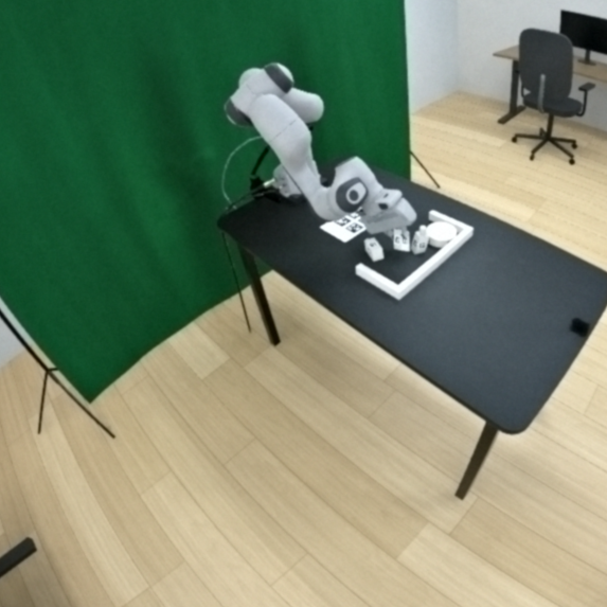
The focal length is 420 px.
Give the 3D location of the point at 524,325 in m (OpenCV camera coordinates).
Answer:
(0.584, 0.067, 0.995)

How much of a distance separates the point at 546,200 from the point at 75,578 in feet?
11.49

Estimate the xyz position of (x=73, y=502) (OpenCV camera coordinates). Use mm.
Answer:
(-1062, 926, 1575)

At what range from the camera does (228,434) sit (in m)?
1.75

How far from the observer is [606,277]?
1045 millimetres

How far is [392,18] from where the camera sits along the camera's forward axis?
1961 millimetres

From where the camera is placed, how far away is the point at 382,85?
7.309 ft

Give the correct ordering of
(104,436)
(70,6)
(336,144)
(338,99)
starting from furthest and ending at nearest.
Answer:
(336,144)
(338,99)
(104,436)
(70,6)

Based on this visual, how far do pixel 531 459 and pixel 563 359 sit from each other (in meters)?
0.75

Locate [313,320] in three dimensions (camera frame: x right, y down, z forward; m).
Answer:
(0.049, 0.087, 2.142)

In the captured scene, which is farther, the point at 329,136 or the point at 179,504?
the point at 329,136

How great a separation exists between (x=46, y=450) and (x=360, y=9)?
9.441ft

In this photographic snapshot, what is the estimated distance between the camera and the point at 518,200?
2.58 m

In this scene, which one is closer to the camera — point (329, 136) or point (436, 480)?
point (436, 480)

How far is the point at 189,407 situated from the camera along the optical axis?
1.88 meters

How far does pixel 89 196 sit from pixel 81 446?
3.899 ft

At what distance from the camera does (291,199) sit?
1578 millimetres

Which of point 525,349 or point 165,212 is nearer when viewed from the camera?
point 525,349

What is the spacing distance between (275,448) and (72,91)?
163.9 cm

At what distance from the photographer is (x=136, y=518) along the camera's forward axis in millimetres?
1509

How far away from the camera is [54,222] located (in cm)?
149.3

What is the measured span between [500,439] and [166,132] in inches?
74.51

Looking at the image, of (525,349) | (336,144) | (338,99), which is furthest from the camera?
(336,144)
